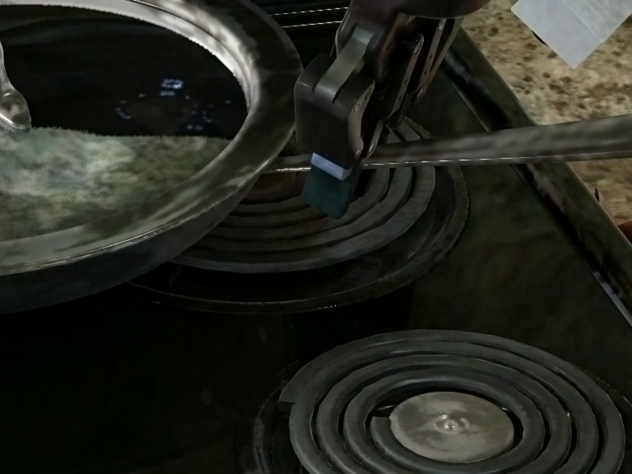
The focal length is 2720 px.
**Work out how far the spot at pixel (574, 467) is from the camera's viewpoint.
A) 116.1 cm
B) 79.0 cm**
A

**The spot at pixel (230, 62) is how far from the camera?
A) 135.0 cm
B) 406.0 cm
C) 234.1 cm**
A

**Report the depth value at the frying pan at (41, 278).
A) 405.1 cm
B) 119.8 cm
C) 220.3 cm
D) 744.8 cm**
B

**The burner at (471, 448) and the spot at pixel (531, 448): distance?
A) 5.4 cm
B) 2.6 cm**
B

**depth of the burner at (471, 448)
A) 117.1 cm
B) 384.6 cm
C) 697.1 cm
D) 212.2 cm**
A

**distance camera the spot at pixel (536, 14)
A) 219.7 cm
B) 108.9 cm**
B

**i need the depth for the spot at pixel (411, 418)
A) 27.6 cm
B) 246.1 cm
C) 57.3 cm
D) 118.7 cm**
D

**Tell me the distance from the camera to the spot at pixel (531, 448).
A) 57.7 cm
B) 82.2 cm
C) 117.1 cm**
C

